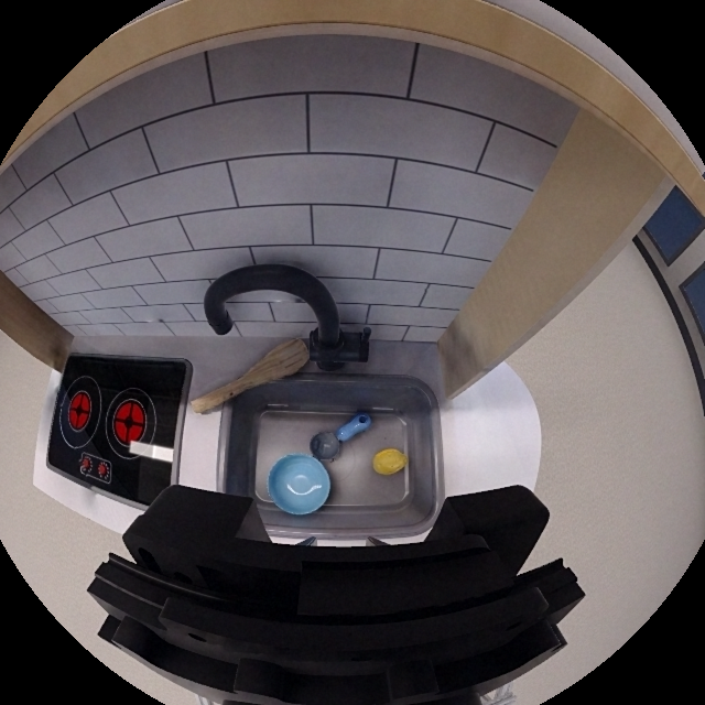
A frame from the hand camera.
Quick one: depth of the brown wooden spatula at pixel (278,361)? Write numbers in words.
Two hundred ninety-eight millimetres.
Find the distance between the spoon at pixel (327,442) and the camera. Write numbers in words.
Three hundred twenty-four millimetres.
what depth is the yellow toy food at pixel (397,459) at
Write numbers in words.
Two hundred ninety-six millimetres.
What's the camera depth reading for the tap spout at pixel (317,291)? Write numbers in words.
One hundred ninety-eight millimetres.
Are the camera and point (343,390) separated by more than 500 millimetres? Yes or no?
No.
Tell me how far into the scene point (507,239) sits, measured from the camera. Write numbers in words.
One hundred seventy-four millimetres.
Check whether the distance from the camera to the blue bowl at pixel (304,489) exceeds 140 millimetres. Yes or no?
Yes.
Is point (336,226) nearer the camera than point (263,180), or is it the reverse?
Point (263,180).
